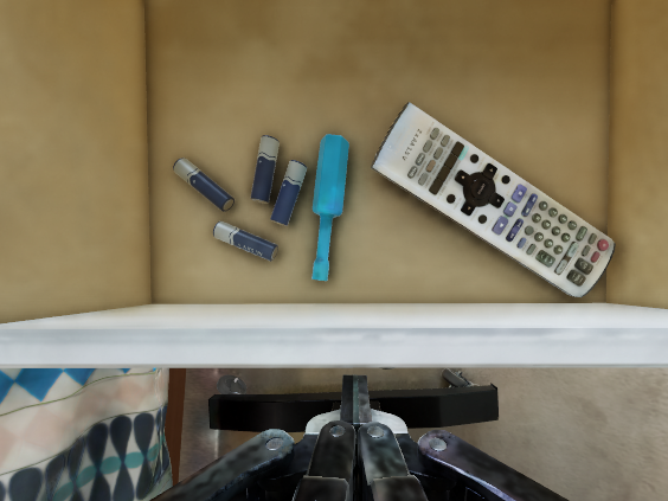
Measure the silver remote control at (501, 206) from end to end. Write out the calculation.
True span ~ 19.0 cm
Opposite edges: (387, 133), (604, 272)
Apparent span = sqrt((604 - 387)**2 + (272 - 133)**2) = 258 px
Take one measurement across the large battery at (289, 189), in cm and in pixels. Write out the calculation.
True span ~ 5.0 cm
Opposite edges: (278, 223), (299, 161)
Apparent span = sqrt((299 - 278)**2 + (223 - 161)**2) = 65 px
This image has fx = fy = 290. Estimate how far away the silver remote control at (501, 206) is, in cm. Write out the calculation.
Depth = focal length * true span / apparent span = 290 * 19.0 / 258 = 21.4 cm
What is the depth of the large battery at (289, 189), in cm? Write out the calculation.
Depth = focal length * true span / apparent span = 290 * 5.0 / 65 = 22.3 cm
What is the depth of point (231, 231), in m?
0.220
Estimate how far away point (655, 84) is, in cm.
19.3
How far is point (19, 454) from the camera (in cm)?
21.3
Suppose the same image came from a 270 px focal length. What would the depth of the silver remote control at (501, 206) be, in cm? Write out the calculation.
Depth = focal length * true span / apparent span = 270 * 19.0 / 258 = 19.9 cm
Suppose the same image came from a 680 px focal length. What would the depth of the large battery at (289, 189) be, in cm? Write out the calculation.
Depth = focal length * true span / apparent span = 680 * 5.0 / 65 = 52.3 cm
